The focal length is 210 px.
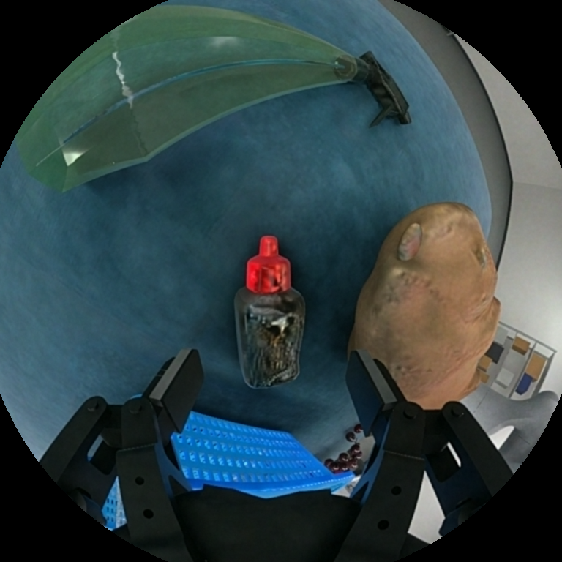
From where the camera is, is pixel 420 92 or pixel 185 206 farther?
pixel 420 92

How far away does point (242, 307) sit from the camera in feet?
0.41

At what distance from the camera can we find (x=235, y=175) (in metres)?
0.13

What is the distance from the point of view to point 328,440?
284 mm

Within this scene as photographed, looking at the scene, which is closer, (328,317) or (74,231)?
(74,231)

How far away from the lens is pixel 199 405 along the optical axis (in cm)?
16.9

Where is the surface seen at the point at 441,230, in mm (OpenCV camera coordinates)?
(86, -27, 86)

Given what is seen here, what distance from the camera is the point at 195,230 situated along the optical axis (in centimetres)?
12.9

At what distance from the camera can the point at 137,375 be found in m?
0.14

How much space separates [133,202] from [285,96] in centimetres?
13.7

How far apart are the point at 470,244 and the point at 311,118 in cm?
14.6

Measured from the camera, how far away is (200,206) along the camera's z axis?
0.13 metres

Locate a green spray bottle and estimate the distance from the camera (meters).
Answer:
[143, 98], 0.046 meters

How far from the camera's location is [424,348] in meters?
0.10

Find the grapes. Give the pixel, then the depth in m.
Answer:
[343, 459], 0.252 m

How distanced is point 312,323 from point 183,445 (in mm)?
149

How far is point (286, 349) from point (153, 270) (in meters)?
0.11

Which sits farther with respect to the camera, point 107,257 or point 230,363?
point 230,363

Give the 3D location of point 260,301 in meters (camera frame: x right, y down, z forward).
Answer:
(-0.012, 0.013, 0.125)
